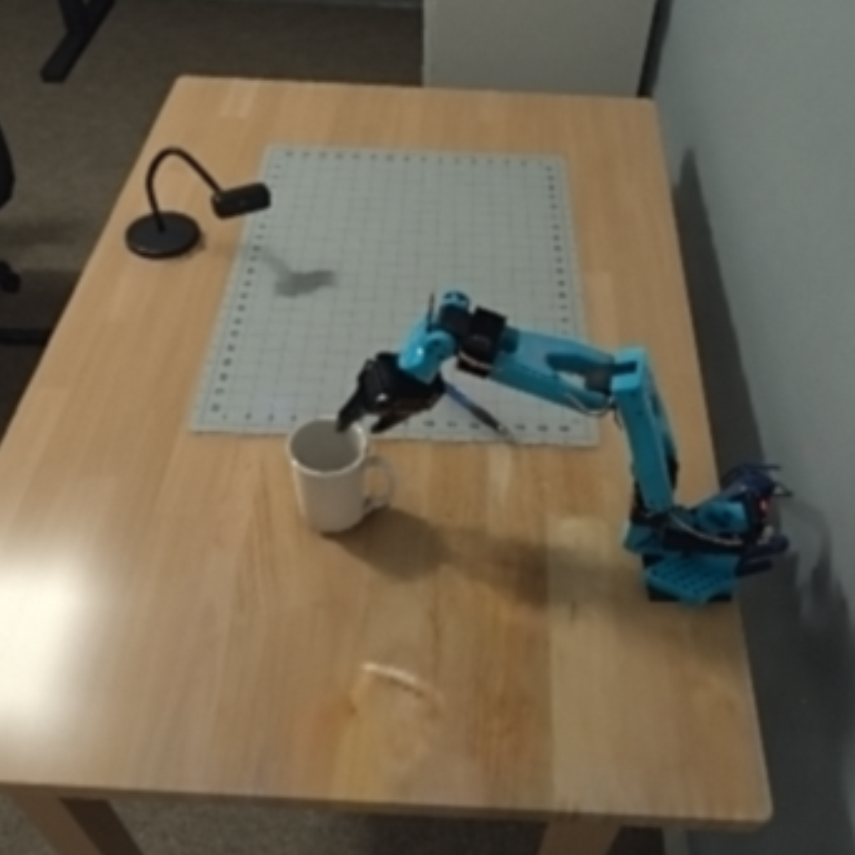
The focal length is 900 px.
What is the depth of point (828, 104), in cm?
98.6
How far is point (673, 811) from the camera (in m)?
0.738
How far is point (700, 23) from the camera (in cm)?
154.0
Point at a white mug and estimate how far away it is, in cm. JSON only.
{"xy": [339, 482], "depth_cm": 84.8}
